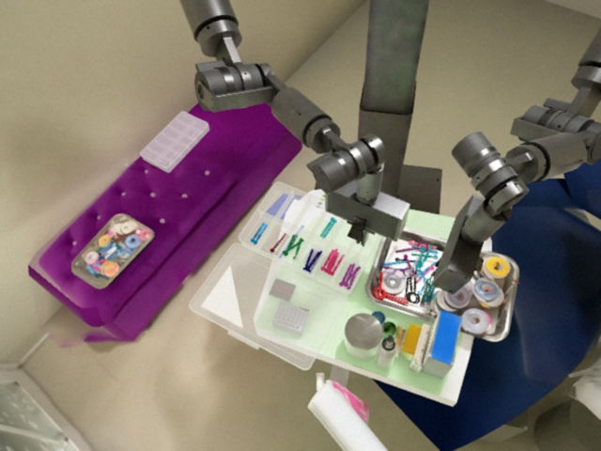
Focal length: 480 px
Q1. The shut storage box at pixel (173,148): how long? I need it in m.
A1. roughly 0.309 m

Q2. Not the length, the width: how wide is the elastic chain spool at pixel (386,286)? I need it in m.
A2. roughly 0.054 m

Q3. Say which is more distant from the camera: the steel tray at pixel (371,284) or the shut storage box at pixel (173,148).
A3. the shut storage box

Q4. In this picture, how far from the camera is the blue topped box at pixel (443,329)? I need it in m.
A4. roughly 0.939 m

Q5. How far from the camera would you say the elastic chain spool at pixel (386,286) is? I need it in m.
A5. roughly 1.093 m

